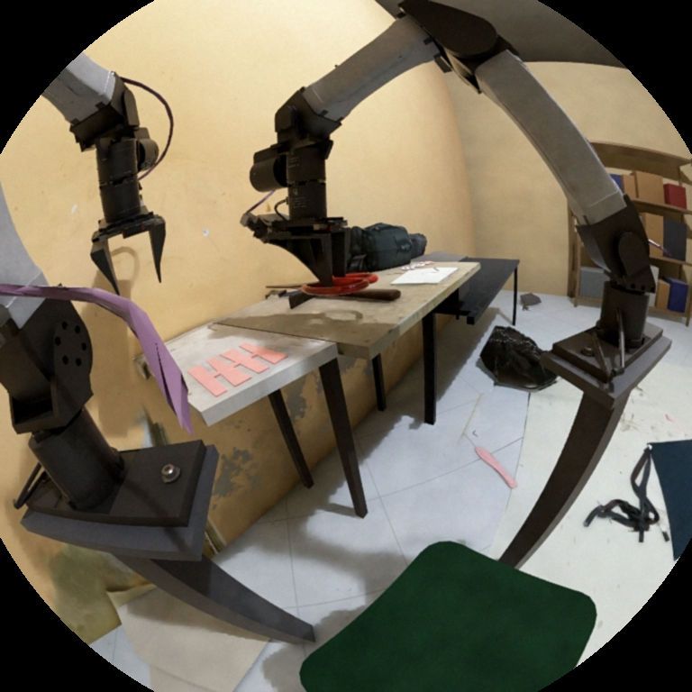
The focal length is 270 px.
Depth ordering question: the surface at (191, 405) in front of the red handled scissors at pixel (350, 282) relative to the camera?
[A] No
[B] Yes
B
Depth ordering question: the dark bag at pixel (506, 354) in front of the dark strips at pixel (601, 514) relative to the camera?
[A] No
[B] Yes
A
Depth ordering question: the white board at pixel (426, 278) in front of the surface at (496, 343) relative to the camera?
[A] No
[B] Yes
B
Depth ordering question: the surface at (297, 584) in front of the surface at (534, 392) relative to the camera?
[A] No
[B] Yes
B
Depth ordering question: the surface at (145, 335) in front of the surface at (296, 124) relative to the camera?
[A] No
[B] Yes
B
